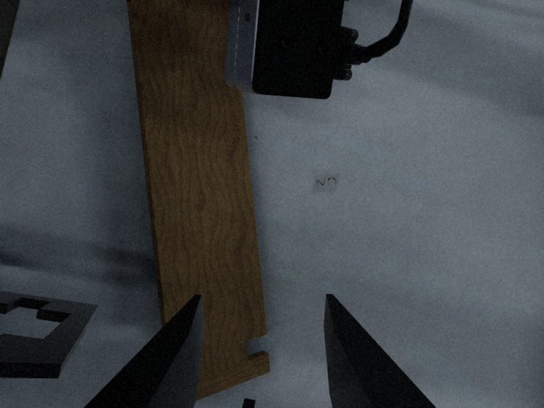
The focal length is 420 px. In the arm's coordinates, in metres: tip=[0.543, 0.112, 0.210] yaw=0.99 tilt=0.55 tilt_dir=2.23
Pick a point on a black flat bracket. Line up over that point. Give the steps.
Black flat bracket: pixel (20, 355)
Going straight down, the gripper lands at: (216, 253)
Offset right in the picture ≈ -0.073 m
Offset up in the picture ≈ -0.023 m
Picture right, in the arm's axes = (cos(yaw), sin(yaw)) = (cos(0.99), sin(0.99)) = (0.549, 0.836)
Picture up, in the arm's axes = (-sin(yaw), cos(yaw)) = (-0.836, 0.549)
Move = offset right × picture right + offset up × picture up = -0.073 × (0.549, 0.836) + (-0.023) × (-0.836, 0.549) = (-0.021, -0.074) m
Goal = tip + move = (0.543, 0.112) + (-0.021, -0.074) = (0.522, 0.038) m
Length of the move = √((-0.021)² + (-0.074)²) = 0.077 m
Lined up before the move (within 0.02 m)? 0.077 ≥ 0.02, so no
